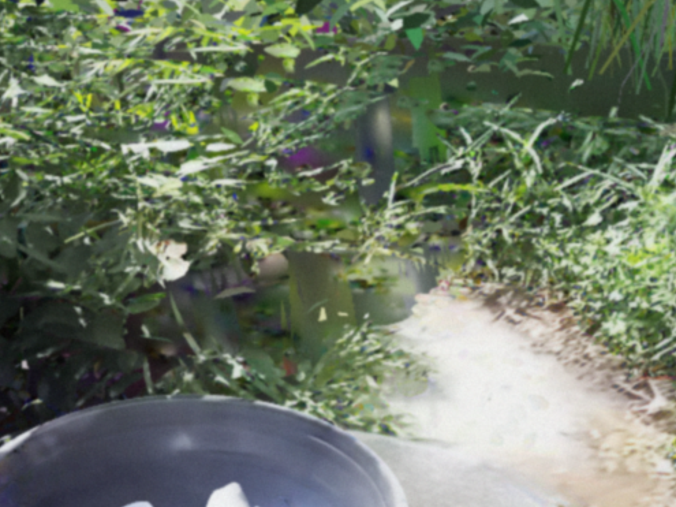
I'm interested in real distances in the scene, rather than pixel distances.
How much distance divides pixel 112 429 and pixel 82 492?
0.096 m

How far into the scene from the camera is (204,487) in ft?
4.342

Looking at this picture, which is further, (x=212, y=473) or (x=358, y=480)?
(x=212, y=473)

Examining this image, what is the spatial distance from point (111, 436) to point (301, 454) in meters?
0.275

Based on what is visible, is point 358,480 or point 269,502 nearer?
point 358,480

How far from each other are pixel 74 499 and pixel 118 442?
3.88 inches

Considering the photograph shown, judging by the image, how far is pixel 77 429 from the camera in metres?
1.260

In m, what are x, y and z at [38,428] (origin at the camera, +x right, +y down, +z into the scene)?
(-0.412, 0.241, 1.225)

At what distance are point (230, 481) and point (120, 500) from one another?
0.522 ft

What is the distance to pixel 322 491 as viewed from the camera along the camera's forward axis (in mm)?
1250

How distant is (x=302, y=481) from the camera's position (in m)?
1.278

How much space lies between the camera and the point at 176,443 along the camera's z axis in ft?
4.336

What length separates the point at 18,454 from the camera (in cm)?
118.4

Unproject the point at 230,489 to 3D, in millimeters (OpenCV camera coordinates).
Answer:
(-145, 318, 1196)

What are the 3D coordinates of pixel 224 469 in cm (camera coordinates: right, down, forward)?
(-16.9, 32.1, 132.2)

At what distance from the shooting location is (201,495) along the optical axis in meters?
1.323

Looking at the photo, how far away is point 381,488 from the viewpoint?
1.143 metres

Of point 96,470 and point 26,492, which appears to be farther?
point 96,470

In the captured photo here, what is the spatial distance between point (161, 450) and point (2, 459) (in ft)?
0.783

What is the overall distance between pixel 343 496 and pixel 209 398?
0.260 m

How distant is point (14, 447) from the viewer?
1.181 m
